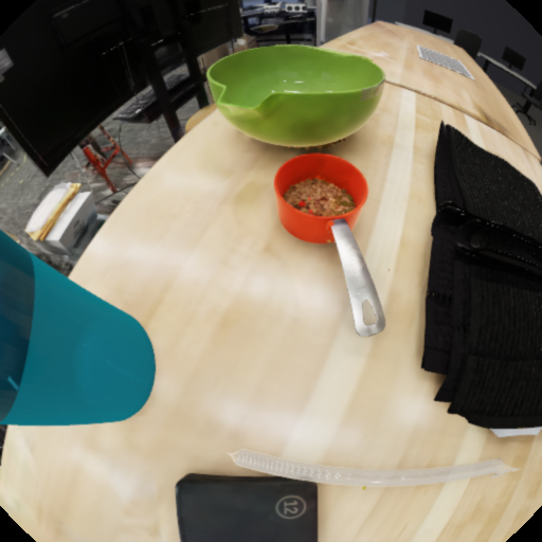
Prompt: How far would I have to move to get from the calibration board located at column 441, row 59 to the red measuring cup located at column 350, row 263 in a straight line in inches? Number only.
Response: 38.9

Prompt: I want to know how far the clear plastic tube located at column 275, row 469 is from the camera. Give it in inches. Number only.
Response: 4.5

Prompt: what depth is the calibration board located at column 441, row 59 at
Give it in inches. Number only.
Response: 19.3

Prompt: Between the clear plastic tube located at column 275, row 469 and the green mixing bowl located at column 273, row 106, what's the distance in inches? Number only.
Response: 9.9

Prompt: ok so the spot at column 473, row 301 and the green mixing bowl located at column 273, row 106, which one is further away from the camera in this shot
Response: green mixing bowl located at column 273, row 106

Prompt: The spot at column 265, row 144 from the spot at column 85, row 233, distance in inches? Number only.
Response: 55.9

